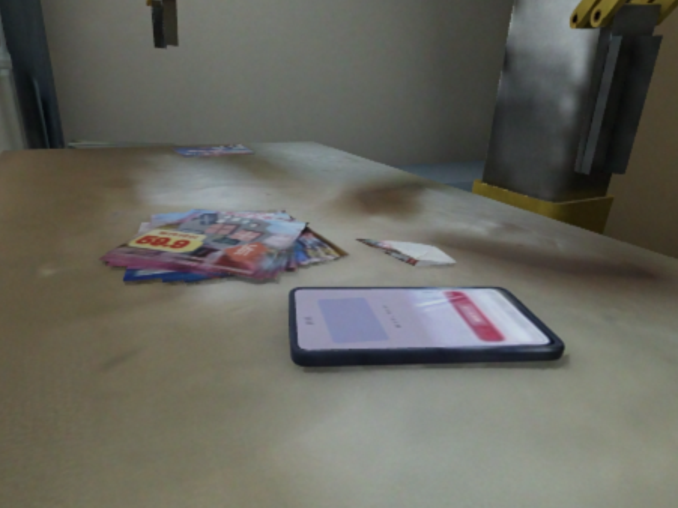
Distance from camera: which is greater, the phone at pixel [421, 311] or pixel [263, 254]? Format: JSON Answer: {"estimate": "pixel [263, 254]"}
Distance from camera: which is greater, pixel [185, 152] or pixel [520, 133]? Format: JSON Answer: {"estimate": "pixel [185, 152]"}
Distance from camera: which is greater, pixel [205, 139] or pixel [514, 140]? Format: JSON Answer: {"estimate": "pixel [205, 139]"}
